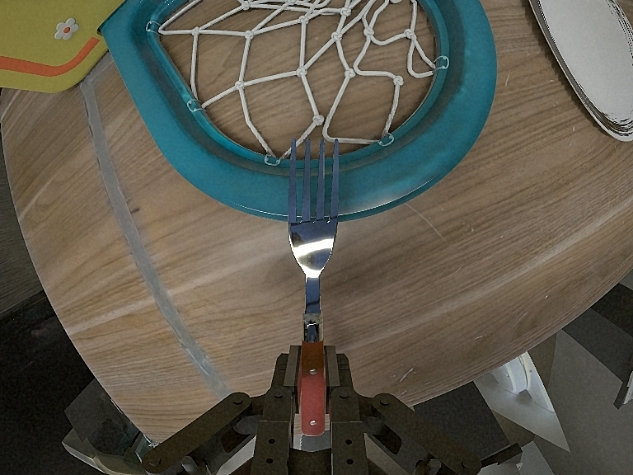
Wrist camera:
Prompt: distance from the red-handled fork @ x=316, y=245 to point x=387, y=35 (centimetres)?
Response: 17.4 cm

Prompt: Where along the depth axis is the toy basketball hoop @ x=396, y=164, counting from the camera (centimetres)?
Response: 15.7 cm

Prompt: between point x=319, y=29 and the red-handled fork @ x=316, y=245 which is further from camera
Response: Point x=319, y=29

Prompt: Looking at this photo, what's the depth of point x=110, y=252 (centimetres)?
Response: 22.1 cm

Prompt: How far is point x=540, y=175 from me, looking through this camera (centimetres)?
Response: 18.9 cm

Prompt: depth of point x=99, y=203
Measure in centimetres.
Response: 20.9 cm

